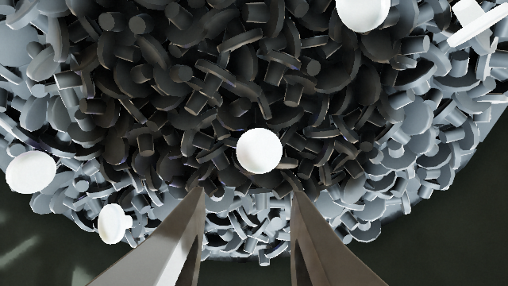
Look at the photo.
**Question:** Which would be closer to the fingertips, the point at (x=18, y=152) or the round cap at pixel (x=263, y=154)? Format: JSON
**Answer:** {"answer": "round cap at pixel (x=263, y=154)"}

**Question:** If you want to line up with the point at (x=128, y=100), is it a left or a right move? Format: JSON
**Answer:** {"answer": "left"}

**Question:** How far must the arm move sideways so the gripper is aligned with the point at (x=19, y=48) in centimetres? Format: JSON Positive means left.
**Answer:** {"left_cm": 7.3}

**Question:** What's the forward offset of the point at (x=19, y=48) from the fingertips along the tool axis in centimetres? Format: JSON
**Answer:** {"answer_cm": 2.5}

**Question:** How far in front of the end effector tip, along its axis, is the point at (x=128, y=100) in centimetres? Format: JSON
**Answer:** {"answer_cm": 2.3}

